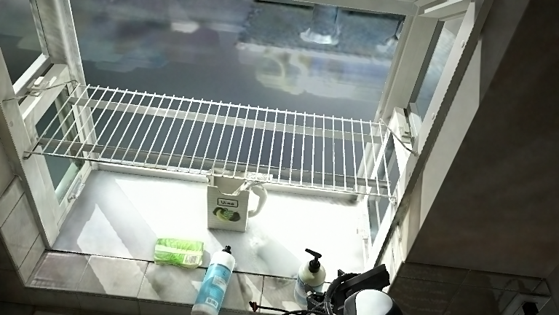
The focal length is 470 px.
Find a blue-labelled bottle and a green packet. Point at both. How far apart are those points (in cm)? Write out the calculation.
Blue-labelled bottle: pixel (224, 262), depth ≈ 119.1 cm
Green packet: pixel (175, 249), depth ≈ 125.2 cm
Gap across the image ≈ 14.1 cm
Depth gap = 125.2 − 119.1 = 6.1 cm
Distance = √(gap across the image² + depth gap²) = √(14.1² + 6.1²) = 15.4 cm
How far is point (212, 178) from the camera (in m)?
1.294
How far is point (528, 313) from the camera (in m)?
1.033
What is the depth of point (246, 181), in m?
1.198
